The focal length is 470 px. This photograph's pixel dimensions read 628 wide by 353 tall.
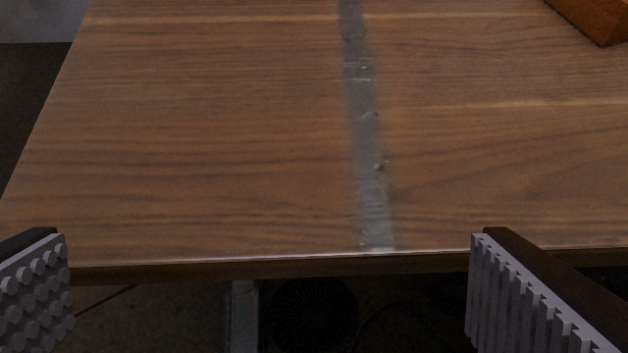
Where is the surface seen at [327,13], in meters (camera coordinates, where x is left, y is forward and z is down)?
(-0.011, 0.387, -0.136)

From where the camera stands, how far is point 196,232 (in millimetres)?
258

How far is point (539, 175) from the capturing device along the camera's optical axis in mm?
283

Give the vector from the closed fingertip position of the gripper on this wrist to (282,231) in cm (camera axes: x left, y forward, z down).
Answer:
(0.9, 14.9, 1.1)

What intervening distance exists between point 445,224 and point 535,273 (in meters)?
0.193

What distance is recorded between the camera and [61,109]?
1.040ft

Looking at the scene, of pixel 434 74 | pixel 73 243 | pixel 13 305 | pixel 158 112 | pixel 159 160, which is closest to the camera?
pixel 13 305

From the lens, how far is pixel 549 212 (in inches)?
10.50

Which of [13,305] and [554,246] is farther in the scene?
[554,246]

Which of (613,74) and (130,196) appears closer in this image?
(130,196)

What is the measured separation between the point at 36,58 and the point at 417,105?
1811 mm

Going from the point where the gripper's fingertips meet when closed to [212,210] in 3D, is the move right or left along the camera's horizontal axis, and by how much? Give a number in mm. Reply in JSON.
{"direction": "left", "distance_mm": 49}

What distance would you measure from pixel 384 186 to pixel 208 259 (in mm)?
109

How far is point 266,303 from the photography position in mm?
1139

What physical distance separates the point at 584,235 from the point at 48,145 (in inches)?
12.78

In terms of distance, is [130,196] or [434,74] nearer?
[130,196]

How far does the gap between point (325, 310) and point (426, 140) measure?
31.69 inches

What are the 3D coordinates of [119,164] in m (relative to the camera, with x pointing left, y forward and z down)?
(0.120, 0.287, -0.008)

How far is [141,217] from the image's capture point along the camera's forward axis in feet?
0.866

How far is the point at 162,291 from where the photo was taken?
1.157 metres

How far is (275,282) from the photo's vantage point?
1.173 m

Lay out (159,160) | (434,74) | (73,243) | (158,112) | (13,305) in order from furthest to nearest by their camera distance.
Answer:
(434,74) > (158,112) > (159,160) > (73,243) > (13,305)

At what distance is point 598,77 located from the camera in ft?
1.110

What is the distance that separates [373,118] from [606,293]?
25.4cm

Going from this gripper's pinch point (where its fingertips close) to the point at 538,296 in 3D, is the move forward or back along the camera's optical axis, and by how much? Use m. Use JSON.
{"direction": "back", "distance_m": 0.042}

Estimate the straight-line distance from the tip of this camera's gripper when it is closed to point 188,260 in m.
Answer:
0.152

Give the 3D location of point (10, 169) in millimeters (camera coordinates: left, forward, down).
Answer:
(908, 1394, -22)
